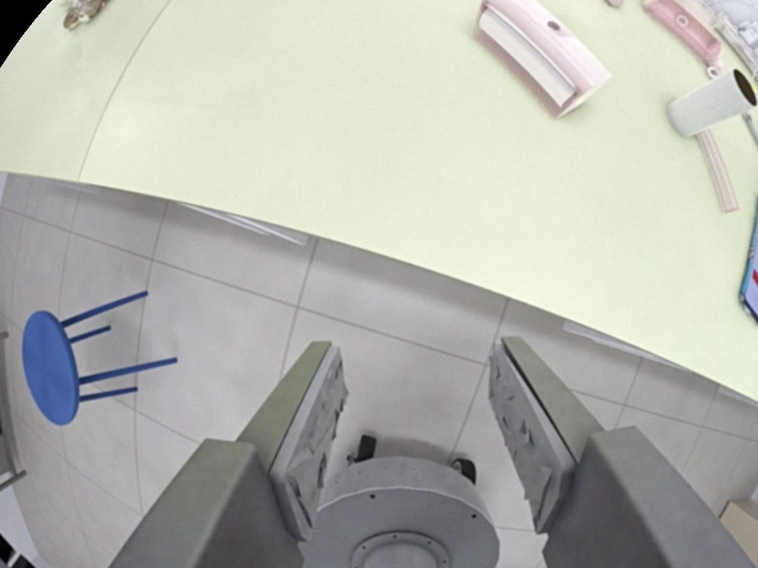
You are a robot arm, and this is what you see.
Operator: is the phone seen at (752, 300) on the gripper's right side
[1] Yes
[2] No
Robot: 1
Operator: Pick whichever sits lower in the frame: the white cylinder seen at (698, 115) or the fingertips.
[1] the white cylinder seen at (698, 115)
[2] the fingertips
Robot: 2
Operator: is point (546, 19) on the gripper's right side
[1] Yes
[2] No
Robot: 1
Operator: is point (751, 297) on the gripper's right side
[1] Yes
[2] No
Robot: 1
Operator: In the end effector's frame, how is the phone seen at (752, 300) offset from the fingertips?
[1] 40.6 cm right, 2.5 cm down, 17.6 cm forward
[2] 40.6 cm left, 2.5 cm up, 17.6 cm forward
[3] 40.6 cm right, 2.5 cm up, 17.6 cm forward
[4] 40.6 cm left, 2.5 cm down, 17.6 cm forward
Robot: 1
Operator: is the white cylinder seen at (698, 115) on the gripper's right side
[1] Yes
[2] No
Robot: 1
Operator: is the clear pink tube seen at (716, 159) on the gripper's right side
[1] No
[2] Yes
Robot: 2
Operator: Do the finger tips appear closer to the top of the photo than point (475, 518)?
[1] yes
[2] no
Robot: 1
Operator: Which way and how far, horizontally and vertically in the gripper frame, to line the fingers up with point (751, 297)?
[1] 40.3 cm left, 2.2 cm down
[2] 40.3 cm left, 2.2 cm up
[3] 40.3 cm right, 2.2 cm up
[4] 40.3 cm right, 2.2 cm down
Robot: 4
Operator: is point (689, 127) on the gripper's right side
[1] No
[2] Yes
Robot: 2
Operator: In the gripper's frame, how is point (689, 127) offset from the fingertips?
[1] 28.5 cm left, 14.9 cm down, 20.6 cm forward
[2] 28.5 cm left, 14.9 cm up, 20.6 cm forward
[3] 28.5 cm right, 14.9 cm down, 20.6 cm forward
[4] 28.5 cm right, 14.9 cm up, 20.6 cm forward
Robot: 4
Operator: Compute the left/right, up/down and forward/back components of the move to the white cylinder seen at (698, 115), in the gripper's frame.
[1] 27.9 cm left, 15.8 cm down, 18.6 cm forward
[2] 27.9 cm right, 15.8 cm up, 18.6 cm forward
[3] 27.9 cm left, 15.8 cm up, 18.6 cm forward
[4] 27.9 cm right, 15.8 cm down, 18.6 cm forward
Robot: 2
